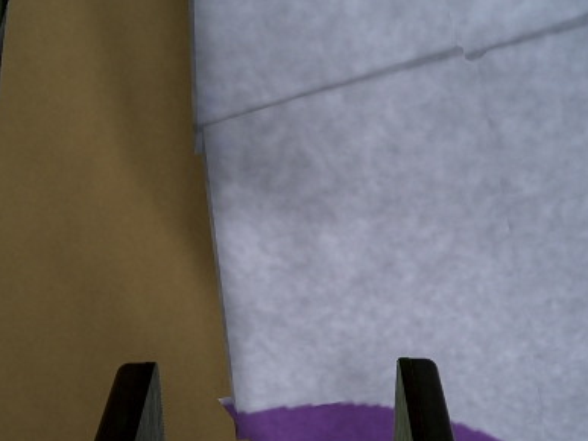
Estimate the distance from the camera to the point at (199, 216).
About 0.264 metres.

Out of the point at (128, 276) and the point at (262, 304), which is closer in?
The point at (262, 304).

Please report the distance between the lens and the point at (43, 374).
About 0.298 metres.

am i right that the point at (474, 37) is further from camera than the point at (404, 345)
No.

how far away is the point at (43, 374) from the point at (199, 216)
About 0.086 metres.

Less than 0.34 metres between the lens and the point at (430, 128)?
Yes.

